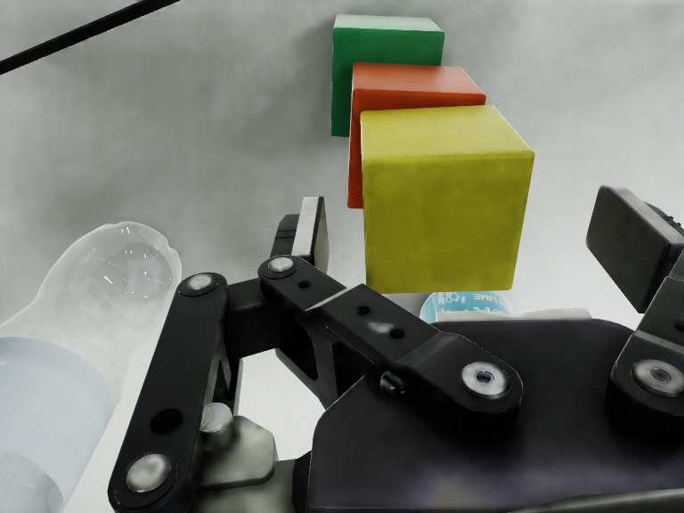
camera to the red cube @ (406,91) distance pls
Measure in inches. Number only.
=> 6.9
How much jaw opening does the yellow cube @ (442,159) require in inches? Number only.
=> 1.9
In terms of distance to the camera, which is greater: the green cube @ (368,45) or the yellow cube @ (442,159)?
=> green cube
